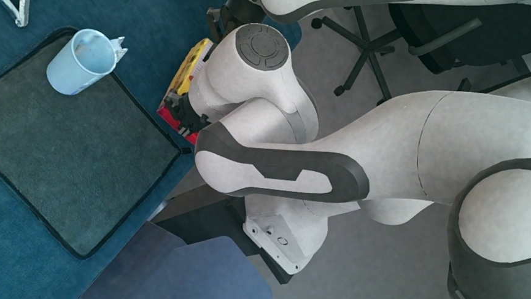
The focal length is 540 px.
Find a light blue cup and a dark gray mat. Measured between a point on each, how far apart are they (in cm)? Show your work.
Light blue cup: at (84, 54), depth ≈ 89.9 cm
Dark gray mat: at (54, 163), depth ≈ 85.7 cm
Difference in the image plane ≈ 18.4 cm
Depth difference = 89.9 − 85.7 = 4.2 cm
Total distance = √(difference in the image plane² + depth difference²) = √(18.4² + 4.2²) = 18.9 cm
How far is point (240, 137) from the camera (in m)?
0.650
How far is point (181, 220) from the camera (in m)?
1.212
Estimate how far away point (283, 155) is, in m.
0.583
